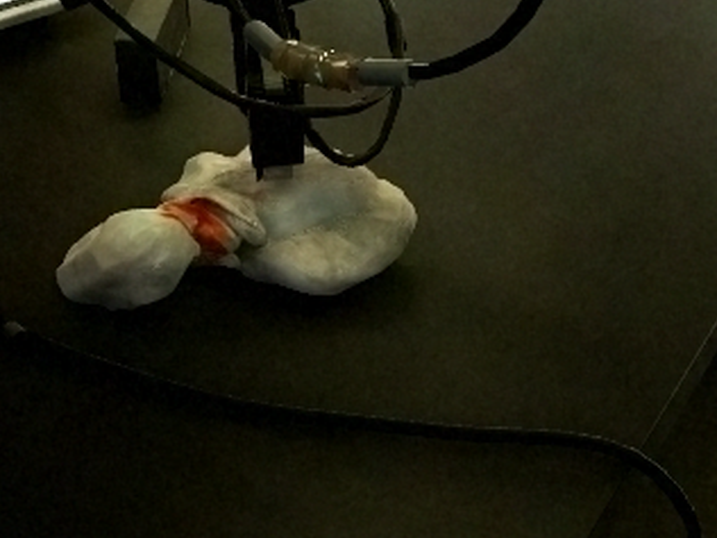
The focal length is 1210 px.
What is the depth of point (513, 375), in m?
0.63
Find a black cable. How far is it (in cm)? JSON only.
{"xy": [289, 414], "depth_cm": 58.3}
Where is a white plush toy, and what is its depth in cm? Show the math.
Pixel: (341, 237)
Edges: (84, 236), (414, 210)
Size in the image = sqrt((414 - 84)**2 + (236 - 210)**2) = 331 px
Physical size ~ 17.8 cm
Depth = focal length * physical size / size in the image = 1210 * 17.8 / 331 = 65.1 cm
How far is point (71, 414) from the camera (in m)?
0.59
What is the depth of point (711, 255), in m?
0.73
